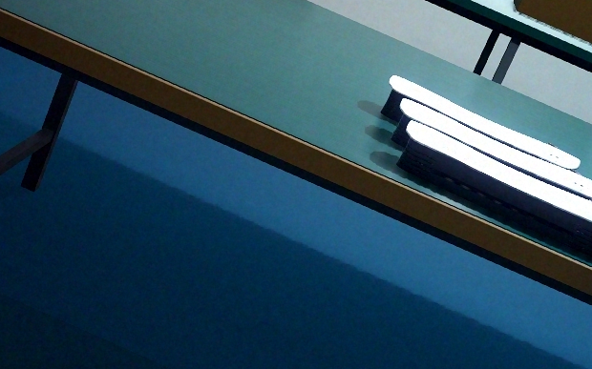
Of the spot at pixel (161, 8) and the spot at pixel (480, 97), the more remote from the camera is the spot at pixel (480, 97).
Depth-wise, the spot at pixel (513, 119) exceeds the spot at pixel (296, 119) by 0.85 meters.
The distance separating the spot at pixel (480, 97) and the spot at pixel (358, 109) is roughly 0.75 meters.
